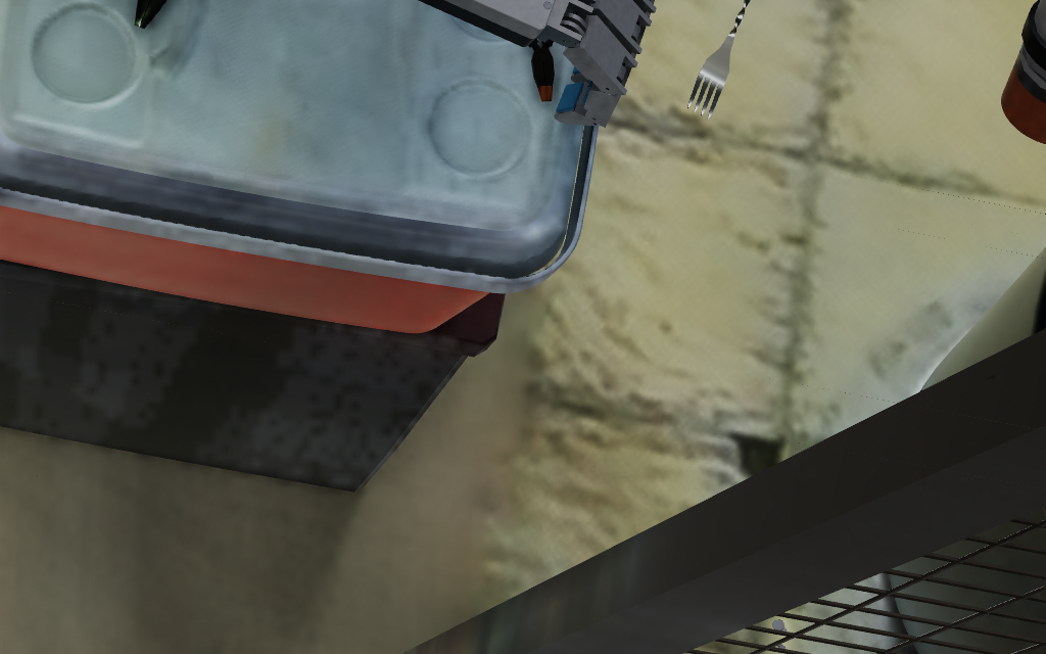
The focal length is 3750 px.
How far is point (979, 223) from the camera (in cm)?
380.7
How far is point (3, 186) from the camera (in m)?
2.629
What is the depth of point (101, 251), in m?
2.836
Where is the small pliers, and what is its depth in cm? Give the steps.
Location: (540, 67)
Opposite edges: (541, 48), (542, 101)
Apparent size = sqrt((542 - 541)**2 + (101 - 48)**2) = 53 px
True size ~ 3.9 cm
Depth = focal length * true size / apparent size = 3750 * 3.9 / 53 = 275.9 cm
